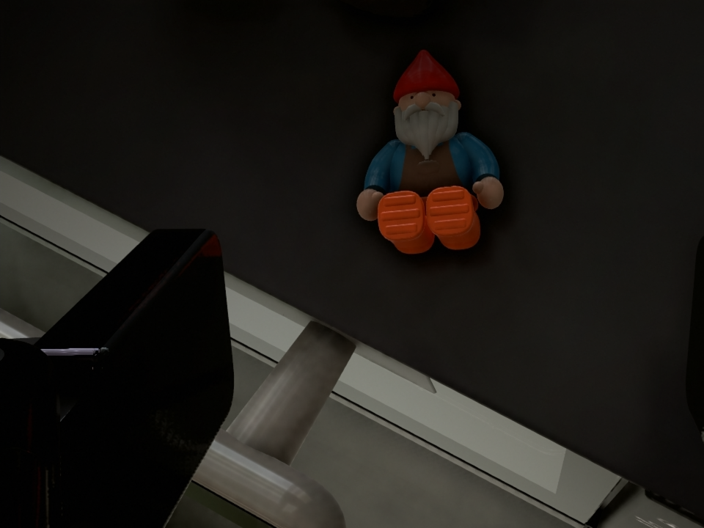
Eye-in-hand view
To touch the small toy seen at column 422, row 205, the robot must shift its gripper 7 millimetres left, 1 millimetre up and 47 millimetres forward.
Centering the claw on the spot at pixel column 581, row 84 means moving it 21 millimetres right and 18 millimetres up.
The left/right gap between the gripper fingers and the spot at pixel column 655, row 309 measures 33 millimetres right.
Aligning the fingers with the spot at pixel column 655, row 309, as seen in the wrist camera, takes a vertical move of 18 millimetres down.
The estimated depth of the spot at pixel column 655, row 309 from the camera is 170 millimetres.
